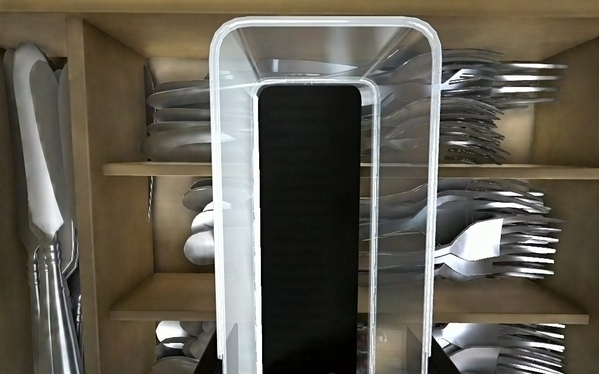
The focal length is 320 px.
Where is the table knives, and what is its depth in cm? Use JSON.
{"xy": [57, 331], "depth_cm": 17.2}
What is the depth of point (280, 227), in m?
0.139
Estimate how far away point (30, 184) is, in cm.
16.7
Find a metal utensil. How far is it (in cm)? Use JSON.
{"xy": [202, 134], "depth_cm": 16.8}
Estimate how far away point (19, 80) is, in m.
0.161
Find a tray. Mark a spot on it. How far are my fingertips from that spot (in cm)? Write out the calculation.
Where the fingertips would meet: at (319, 341), depth: about 11.8 cm
Tray: at (310, 215), depth: about 13.9 cm
Forward = object depth - fingertip depth = 13.9 - 11.8 = 2.1 cm
Right of the fingertips: about -0.2 cm
Down from the fingertips: about -4.4 cm
Distance = sqrt(forward^2 + right^2 + down^2) = sqrt(2.1^2 + (-0.2)^2 + (-4.4)^2) = 4.9 cm
